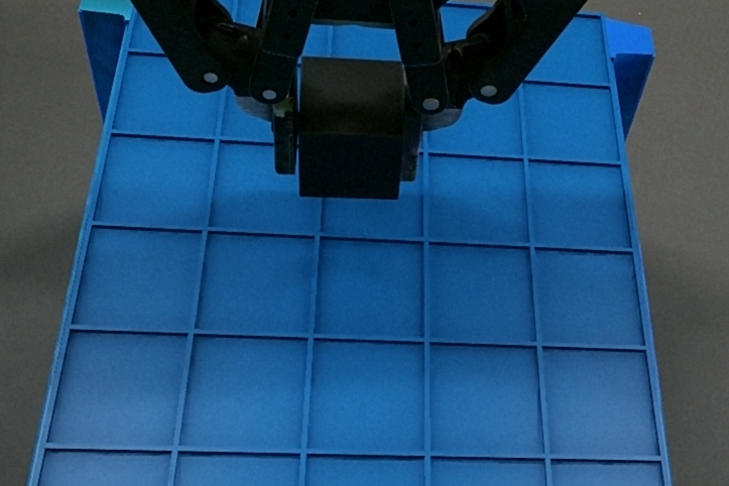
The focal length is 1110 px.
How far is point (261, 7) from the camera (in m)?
0.347
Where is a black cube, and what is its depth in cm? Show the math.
Position in the image: (341, 130)
Opposite edges: (349, 198), (353, 58)
Apparent size = sqrt((353 - 349)^2 + (198 - 58)^2) = 140 px
Physical size ≈ 4.9 cm
Depth = focal length * physical size / apparent size = 1110 * 4.9 / 140 = 38.9 cm
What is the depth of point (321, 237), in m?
0.415
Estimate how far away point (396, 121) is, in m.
0.373
